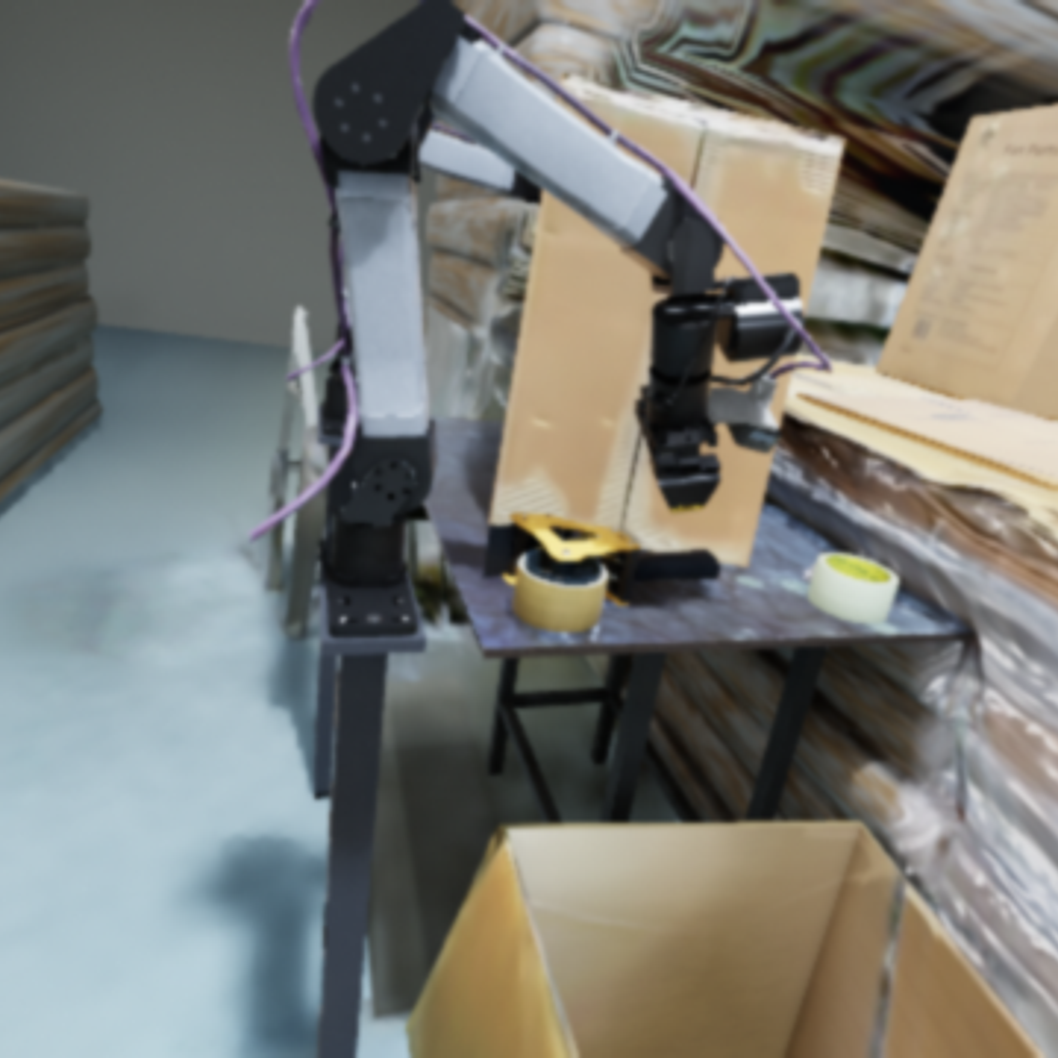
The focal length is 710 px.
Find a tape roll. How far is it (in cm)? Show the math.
Position in the image: (553, 603)
Edges: (514, 590), (601, 603)
Size in the image = sqrt((601 - 514)^2 + (603 - 590)^2) = 88 px
Real size ≈ 8.2 cm
Depth = focal length * real size / size in the image = 710 * 8.2 / 88 = 66.2 cm
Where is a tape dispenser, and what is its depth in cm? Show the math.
Position in the image: (506, 548)
Edges: (488, 541), (701, 581)
Size in the image = sqrt((701 - 488)^2 + (581 - 541)^2) = 217 px
Real size ≈ 23.7 cm
Depth = focal length * real size / size in the image = 710 * 23.7 / 217 = 77.5 cm
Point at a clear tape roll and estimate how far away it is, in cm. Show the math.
Position in the image: (859, 592)
Edges: (805, 573), (893, 602)
Size in the image = sqrt((893 - 805)^2 + (602 - 573)^2) = 93 px
Real size ≈ 11.1 cm
Depth = focal length * real size / size in the image = 710 * 11.1 / 93 = 84.7 cm
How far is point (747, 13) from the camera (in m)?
1.43
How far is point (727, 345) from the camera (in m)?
0.62
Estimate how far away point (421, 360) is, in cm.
58.5
